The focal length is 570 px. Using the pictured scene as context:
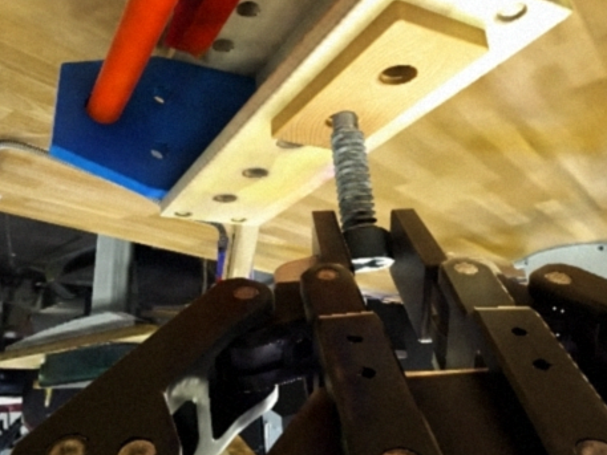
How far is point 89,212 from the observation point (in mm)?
687

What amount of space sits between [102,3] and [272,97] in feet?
0.58

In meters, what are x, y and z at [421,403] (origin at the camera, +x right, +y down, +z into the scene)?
(0.019, 0.028, 0.094)

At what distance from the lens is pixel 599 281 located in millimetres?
124

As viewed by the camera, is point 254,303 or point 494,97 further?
point 494,97

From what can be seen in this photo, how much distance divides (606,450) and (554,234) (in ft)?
3.00

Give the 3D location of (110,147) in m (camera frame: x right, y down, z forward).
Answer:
(-0.116, -0.048, 0.335)

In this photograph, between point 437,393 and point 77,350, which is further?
point 77,350

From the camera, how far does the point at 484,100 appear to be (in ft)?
1.59

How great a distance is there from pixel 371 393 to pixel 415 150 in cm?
50.9

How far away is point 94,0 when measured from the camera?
0.33 metres

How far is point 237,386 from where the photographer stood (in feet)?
0.41

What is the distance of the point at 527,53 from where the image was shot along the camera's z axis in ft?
1.38

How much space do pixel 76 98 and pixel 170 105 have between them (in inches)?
2.32

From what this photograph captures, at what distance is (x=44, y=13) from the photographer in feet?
1.11

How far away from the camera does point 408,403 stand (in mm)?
85

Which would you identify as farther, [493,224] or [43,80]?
[493,224]
